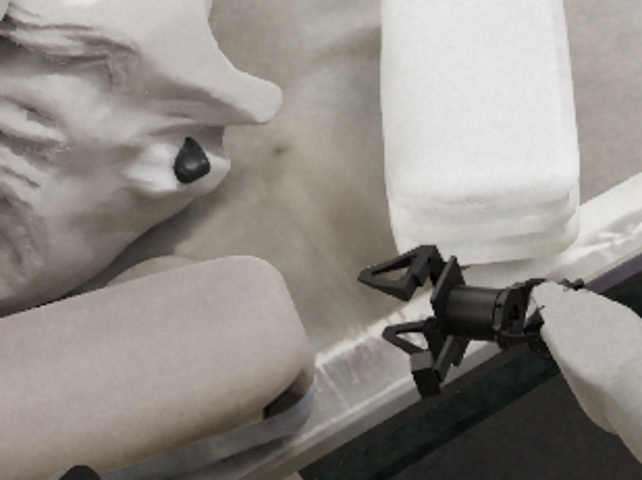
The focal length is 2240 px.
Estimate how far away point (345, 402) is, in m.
2.525
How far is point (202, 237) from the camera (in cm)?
268.8
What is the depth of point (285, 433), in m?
2.453
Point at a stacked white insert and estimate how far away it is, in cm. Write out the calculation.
Position in the image: (480, 48)
Edges: (380, 73), (569, 56)
Size in pixels = sqrt((569 - 380)^2 + (73 - 56)^2) = 190 px
Real size: about 22.6 cm
Distance from the camera = focal length * real size / size in pixels = 2240 * 22.6 / 190 = 266.4 cm
